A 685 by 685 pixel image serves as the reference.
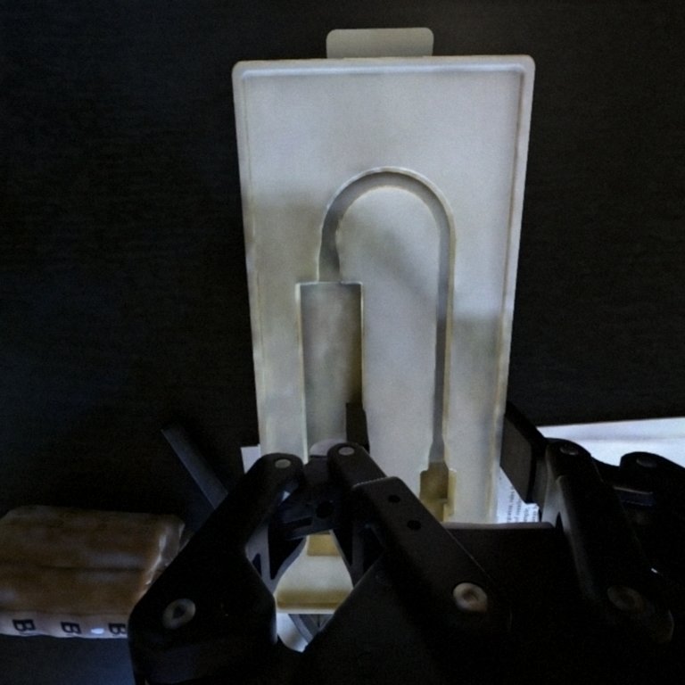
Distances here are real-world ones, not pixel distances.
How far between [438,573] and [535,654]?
0.018m

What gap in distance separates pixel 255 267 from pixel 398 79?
74 millimetres

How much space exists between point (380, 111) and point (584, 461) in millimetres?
120

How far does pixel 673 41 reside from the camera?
150mm

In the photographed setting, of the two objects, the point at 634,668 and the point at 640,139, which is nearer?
the point at 634,668

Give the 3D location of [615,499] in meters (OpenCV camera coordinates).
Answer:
(0.060, 0.035, 0.089)

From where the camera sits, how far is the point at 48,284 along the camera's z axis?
0.577 feet

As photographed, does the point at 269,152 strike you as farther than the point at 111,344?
No

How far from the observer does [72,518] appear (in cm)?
18.2

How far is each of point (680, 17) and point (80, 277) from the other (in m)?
0.258

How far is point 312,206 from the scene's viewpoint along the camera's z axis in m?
0.134

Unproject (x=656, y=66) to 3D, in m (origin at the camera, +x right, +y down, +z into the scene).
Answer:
(0.119, -0.105, 0.153)

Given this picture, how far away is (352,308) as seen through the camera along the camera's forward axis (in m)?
0.154

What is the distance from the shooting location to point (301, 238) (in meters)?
0.137

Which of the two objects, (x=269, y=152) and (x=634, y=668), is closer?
(x=634, y=668)

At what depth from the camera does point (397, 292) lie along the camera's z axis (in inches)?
5.54

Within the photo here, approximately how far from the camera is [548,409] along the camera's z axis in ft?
0.627

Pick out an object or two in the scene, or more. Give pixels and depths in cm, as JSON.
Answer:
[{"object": "thin flat stick", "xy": [196, 465], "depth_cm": 18.8}]
